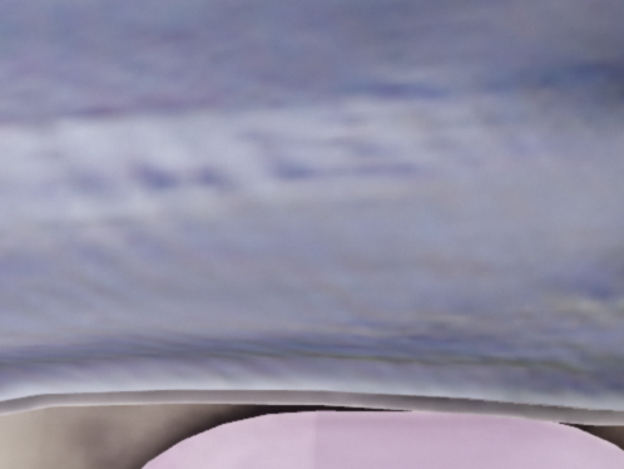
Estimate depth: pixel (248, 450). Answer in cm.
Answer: 10
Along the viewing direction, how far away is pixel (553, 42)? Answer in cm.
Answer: 6
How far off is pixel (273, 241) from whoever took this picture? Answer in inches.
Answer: 2
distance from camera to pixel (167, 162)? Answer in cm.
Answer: 6
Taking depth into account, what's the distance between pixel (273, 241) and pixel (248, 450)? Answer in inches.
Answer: 2
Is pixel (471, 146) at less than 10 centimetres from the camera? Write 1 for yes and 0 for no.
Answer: 1
